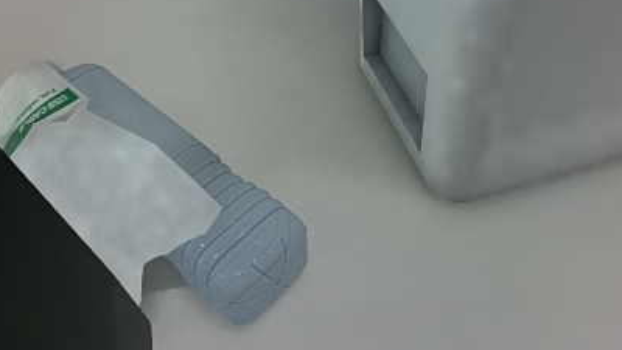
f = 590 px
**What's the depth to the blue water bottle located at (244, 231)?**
The estimated depth of the blue water bottle located at (244, 231) from the camera is 31.8 cm.

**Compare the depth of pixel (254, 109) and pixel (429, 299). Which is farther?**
In this photo, of pixel (254, 109) and pixel (429, 299), the more distant one is pixel (254, 109).

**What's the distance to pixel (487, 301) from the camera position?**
From the lens, pixel (487, 301) is about 35.1 cm away.

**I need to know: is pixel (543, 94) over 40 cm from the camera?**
No

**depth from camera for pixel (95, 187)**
Pixel (95, 187) has a depth from the camera of 33.8 cm.

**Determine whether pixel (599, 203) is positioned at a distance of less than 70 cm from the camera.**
Yes

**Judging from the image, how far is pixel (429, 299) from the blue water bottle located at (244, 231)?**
The distance from pixel (429, 299) to the blue water bottle located at (244, 231) is 11.9 cm.

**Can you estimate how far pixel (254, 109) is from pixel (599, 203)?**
Pixel (254, 109) lies at a distance from pixel (599, 203) of about 24.9 cm.

